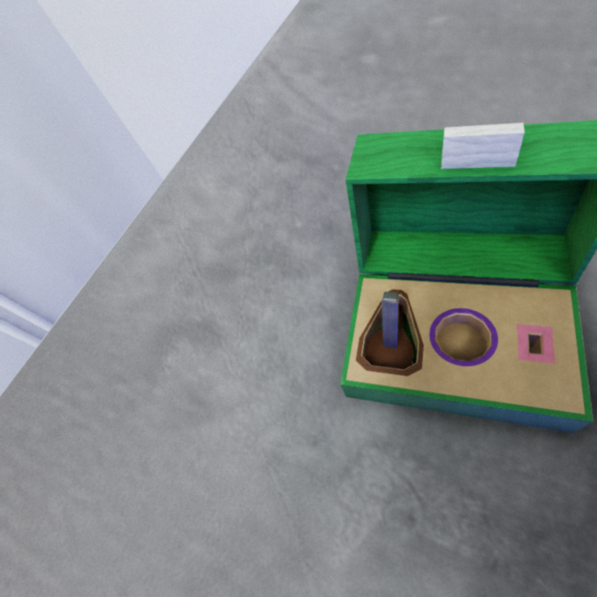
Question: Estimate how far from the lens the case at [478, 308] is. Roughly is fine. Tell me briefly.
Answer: 21 centimeters from the camera.

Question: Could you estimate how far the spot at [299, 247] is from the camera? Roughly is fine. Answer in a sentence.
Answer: I'd estimate 30 centimeters.

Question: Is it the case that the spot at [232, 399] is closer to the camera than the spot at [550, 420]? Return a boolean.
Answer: False

